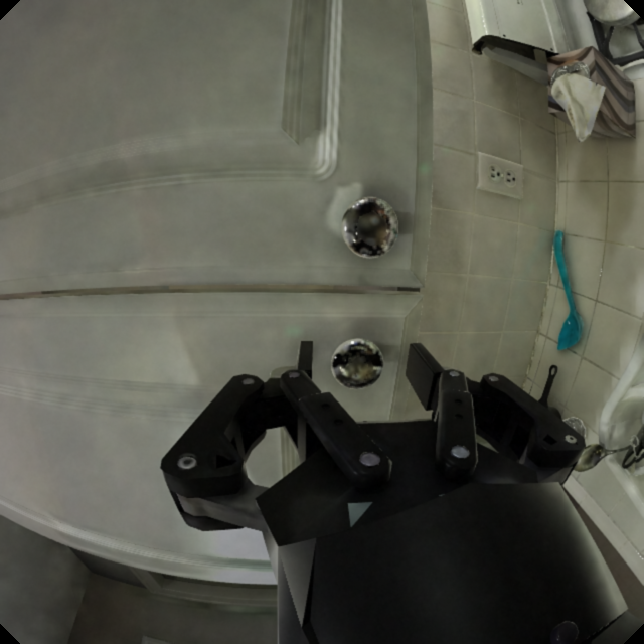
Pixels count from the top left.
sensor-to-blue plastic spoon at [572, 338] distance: 18 in.
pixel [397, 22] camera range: 5 in.
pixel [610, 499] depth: 12 in.
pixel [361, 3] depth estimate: 4 in.
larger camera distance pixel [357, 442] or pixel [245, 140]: Pixel [245, 140].
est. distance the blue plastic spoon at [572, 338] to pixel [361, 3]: 24 in.
